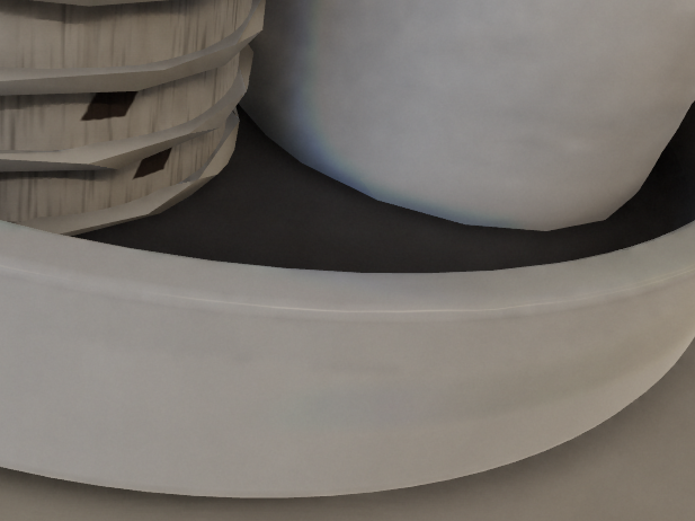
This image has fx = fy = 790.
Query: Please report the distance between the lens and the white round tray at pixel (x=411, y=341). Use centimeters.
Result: Around 8.2 cm.
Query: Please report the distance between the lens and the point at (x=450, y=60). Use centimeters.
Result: Around 12.2 cm.
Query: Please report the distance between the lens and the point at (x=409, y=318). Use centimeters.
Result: Around 7.9 cm.
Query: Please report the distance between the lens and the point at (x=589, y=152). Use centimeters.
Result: Around 13.4 cm.
